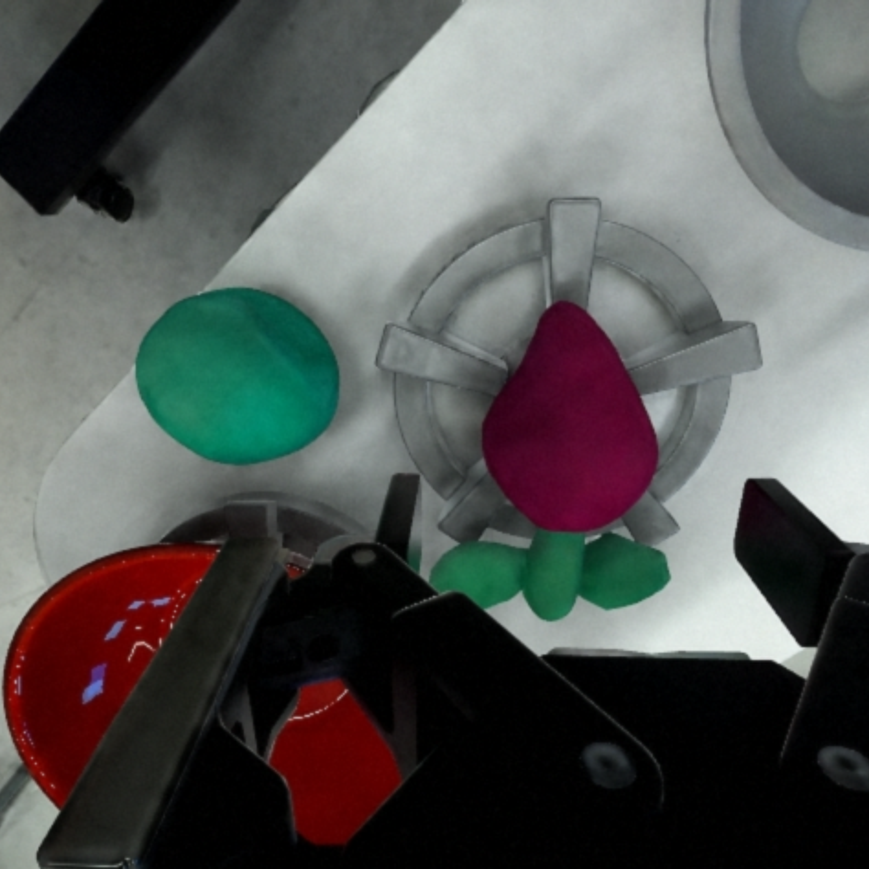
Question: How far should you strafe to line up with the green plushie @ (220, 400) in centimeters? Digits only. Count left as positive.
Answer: 11

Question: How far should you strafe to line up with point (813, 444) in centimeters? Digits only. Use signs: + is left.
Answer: -12

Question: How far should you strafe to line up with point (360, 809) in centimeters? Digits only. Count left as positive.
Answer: 7

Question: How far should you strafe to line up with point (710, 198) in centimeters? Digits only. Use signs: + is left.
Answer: -6

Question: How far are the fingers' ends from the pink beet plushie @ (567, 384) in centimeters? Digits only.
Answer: 4

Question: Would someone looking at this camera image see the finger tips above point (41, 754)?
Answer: yes

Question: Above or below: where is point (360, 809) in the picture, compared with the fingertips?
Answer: below

